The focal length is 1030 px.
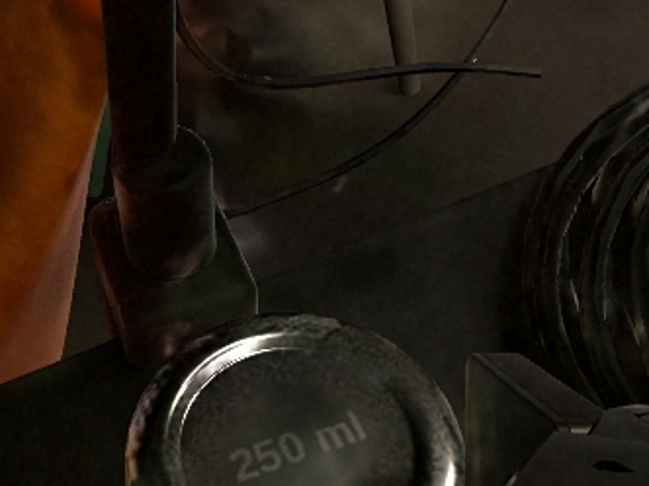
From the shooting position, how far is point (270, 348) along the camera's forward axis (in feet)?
0.57

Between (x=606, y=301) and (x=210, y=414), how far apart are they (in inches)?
5.18

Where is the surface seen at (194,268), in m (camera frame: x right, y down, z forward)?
(-0.031, 0.006, 0.244)

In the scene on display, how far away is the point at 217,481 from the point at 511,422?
56 mm

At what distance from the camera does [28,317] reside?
1.276 ft

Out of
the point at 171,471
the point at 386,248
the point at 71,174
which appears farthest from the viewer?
the point at 71,174

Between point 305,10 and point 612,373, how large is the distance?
1361mm

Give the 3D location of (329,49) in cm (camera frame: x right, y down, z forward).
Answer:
(0.7, -28.0, 148.0)

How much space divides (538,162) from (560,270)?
1115 millimetres

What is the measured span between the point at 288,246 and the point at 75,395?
3.255 ft

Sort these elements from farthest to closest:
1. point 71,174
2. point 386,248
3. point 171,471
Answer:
point 71,174, point 386,248, point 171,471

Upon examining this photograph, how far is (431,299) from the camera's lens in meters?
0.27

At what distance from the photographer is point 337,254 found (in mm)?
278

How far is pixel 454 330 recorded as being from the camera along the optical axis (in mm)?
264

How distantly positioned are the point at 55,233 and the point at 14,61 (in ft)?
0.21

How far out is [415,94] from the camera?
56.18 inches

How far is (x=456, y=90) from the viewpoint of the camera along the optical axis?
143.7 centimetres

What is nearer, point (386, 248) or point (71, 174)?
point (386, 248)

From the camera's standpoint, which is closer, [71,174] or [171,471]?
[171,471]

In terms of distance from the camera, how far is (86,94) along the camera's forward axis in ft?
1.14

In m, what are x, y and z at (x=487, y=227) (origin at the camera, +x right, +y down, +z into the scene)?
(0.044, -0.004, 0.287)

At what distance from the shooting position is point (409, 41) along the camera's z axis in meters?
1.35
